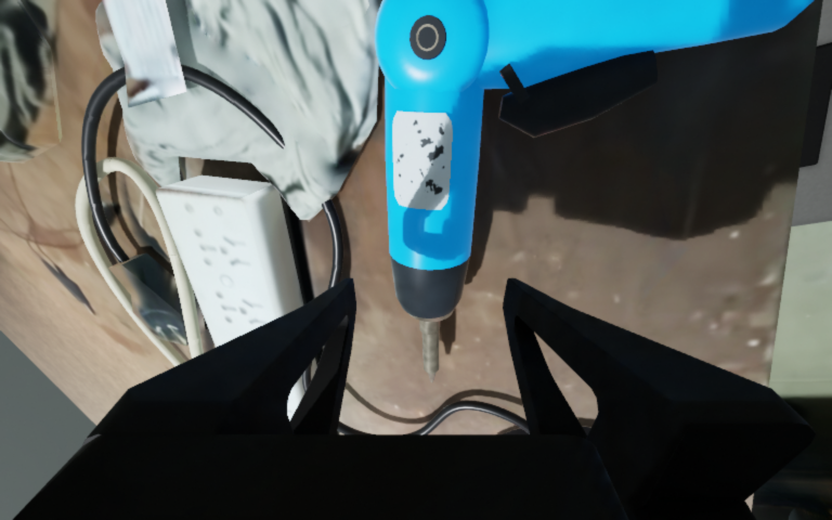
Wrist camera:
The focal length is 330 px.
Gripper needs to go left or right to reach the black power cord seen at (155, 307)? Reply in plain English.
In the photo, the black power cord seen at (155, 307) is found to the left of the gripper.
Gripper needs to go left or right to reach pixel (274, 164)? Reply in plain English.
In the photo, pixel (274, 164) is found to the left of the gripper.
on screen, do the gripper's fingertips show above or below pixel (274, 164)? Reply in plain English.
In the frame, the gripper's fingertips are below pixel (274, 164).
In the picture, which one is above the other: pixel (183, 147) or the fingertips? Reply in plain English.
Pixel (183, 147) appears above the fingertips in the picture.
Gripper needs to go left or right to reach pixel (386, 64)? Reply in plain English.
In the photo, pixel (386, 64) is found to the left of the gripper.
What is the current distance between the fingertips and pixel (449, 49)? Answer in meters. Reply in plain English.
The gap between the jaw tips and pixel (449, 49) is about 0.084 m.
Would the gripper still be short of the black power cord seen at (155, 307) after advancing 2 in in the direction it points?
Yes
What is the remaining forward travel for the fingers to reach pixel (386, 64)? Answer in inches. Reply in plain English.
The forward distance from the fingertips along the tool axis to pixel (386, 64) is 1.4 in.
